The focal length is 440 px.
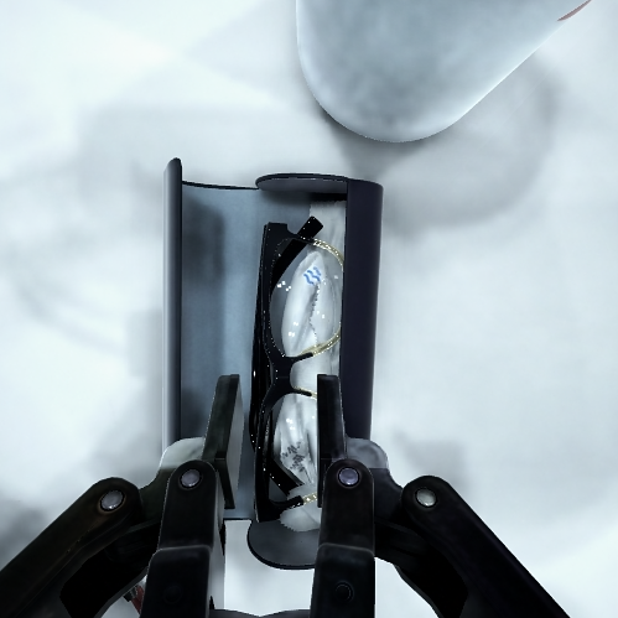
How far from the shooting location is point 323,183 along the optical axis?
18.0cm

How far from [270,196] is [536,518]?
0.685ft

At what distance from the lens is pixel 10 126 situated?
0.658ft

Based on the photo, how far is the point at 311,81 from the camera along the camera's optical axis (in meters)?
0.19

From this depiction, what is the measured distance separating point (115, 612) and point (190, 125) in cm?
24.7

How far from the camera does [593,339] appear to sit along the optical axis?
21.6 cm

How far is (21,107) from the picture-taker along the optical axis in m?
0.20

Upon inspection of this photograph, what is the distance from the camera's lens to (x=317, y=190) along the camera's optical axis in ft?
0.65

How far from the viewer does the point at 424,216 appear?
0.682 ft

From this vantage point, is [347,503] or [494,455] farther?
[494,455]

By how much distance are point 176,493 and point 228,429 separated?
25 mm

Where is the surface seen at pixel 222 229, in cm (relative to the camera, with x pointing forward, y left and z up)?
(20.4, 4.0, 3.7)

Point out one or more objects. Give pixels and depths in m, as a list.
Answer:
- glasses (285, 297): 0.187 m

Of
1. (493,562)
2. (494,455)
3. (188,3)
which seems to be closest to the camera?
(493,562)

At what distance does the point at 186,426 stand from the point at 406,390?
4.22 inches

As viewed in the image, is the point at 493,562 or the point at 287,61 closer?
the point at 493,562

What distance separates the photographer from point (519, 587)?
3.49 inches

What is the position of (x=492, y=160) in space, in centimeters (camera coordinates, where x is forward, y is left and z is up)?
(20.5, -8.6, 6.9)
